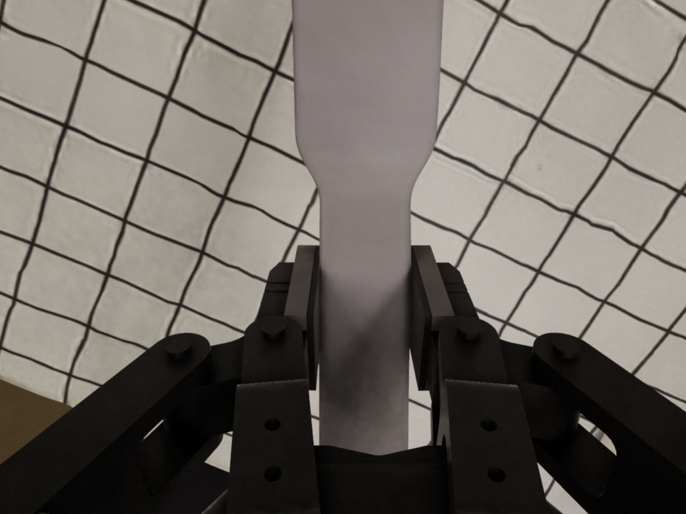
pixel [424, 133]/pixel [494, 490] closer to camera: pixel [494, 490]
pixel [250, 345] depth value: 10.5 cm
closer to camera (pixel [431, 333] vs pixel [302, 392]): pixel [302, 392]
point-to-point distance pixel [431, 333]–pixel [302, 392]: 4.1 cm
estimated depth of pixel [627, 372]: 9.8 cm
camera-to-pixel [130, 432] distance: 8.7 cm
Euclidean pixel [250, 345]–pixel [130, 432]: 2.7 cm
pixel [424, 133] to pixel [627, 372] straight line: 7.1 cm
